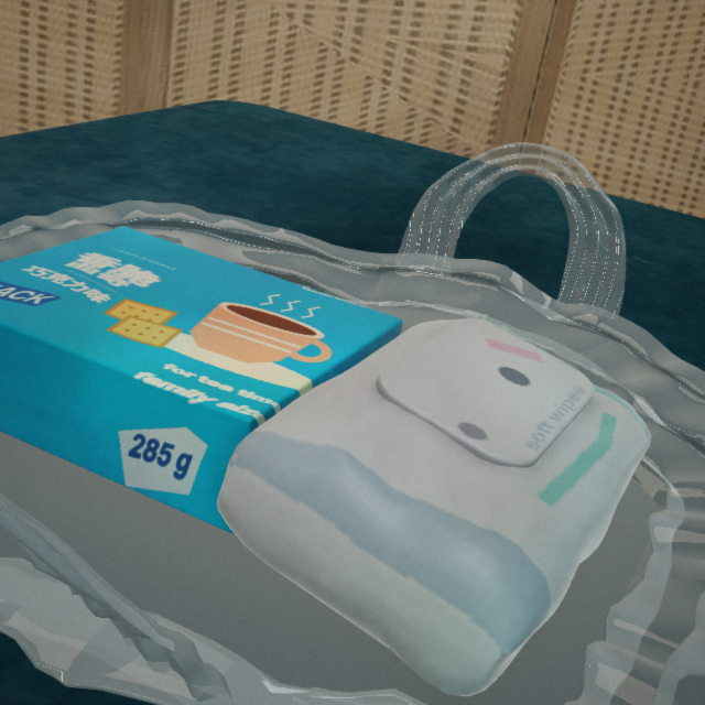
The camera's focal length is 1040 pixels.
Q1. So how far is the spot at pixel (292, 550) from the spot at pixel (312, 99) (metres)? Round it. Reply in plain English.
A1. Around 1.0 m, point to point.

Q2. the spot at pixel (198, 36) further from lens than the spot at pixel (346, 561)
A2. Yes.

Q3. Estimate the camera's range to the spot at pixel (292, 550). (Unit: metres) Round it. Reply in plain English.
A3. Depth: 0.3 m.

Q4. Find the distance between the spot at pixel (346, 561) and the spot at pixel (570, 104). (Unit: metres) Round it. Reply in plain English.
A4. It comes to 1.0 m.

